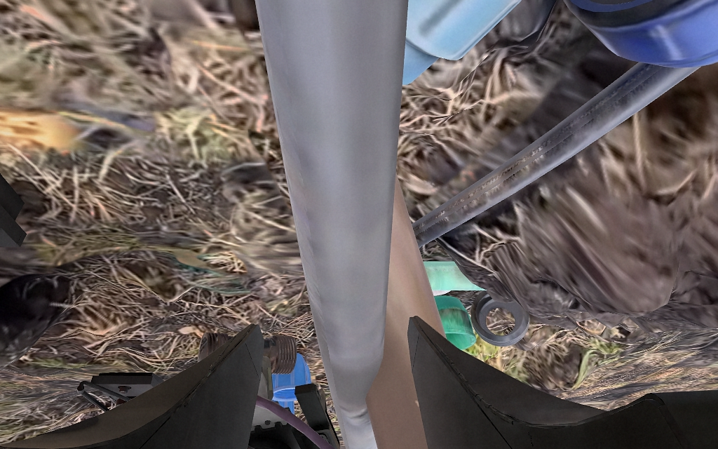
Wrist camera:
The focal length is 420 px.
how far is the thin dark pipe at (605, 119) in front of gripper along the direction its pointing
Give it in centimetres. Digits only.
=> 9
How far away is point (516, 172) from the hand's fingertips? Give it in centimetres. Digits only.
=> 14
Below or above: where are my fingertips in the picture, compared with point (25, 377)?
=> above
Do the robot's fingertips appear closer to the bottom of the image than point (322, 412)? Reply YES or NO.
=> NO
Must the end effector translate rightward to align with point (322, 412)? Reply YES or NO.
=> NO
